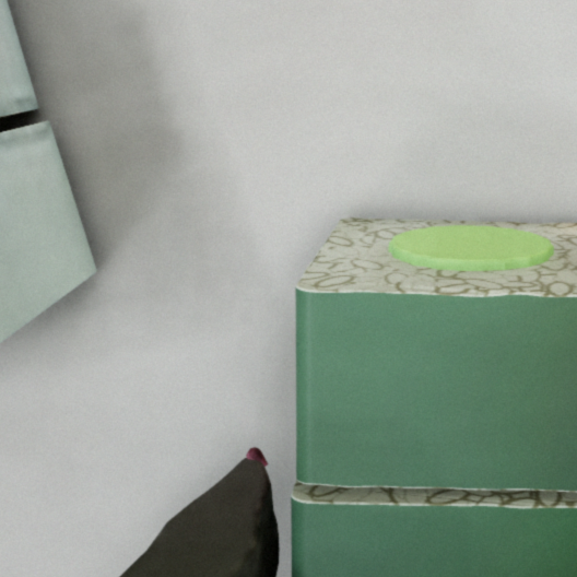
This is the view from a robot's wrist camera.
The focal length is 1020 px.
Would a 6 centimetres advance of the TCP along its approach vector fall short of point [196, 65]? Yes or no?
no
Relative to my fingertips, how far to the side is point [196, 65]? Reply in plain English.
Should be 3.5 centimetres to the left.
